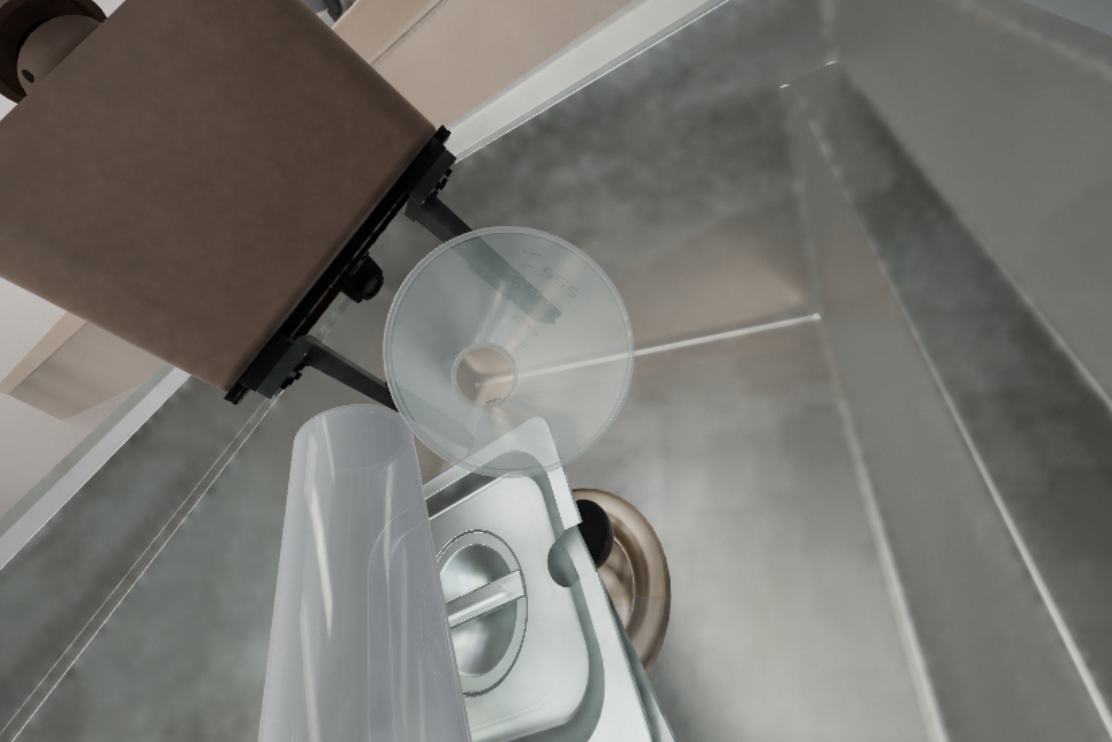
Query: How much is the width of the clear plastic cup seen at (479, 366)? No need to be exact.
Result: 9 cm
Query: How much distance separates the camera from the clear plastic cup seen at (479, 366)? No need to be exact.
Result: 31 cm
